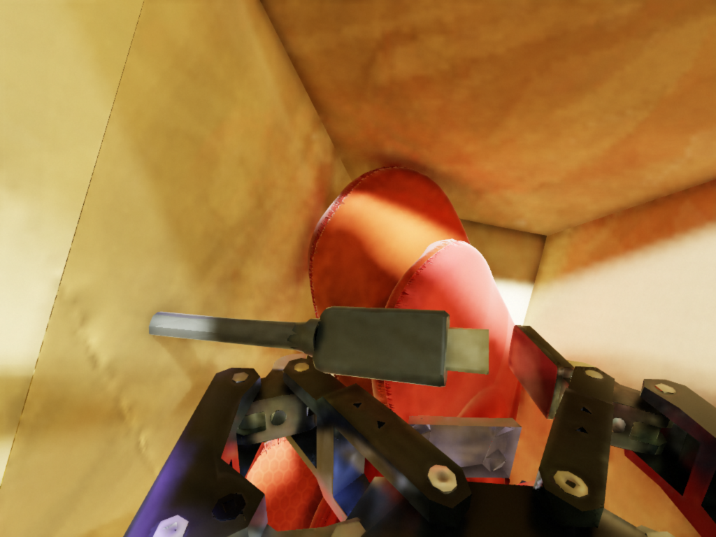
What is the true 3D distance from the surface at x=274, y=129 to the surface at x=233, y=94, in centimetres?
2.8
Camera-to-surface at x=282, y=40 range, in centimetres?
10.8
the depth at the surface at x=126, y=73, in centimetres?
6.1
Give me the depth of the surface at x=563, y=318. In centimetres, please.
21.4
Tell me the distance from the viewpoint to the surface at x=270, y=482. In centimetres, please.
18.0
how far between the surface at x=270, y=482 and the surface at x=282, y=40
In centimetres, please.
19.8
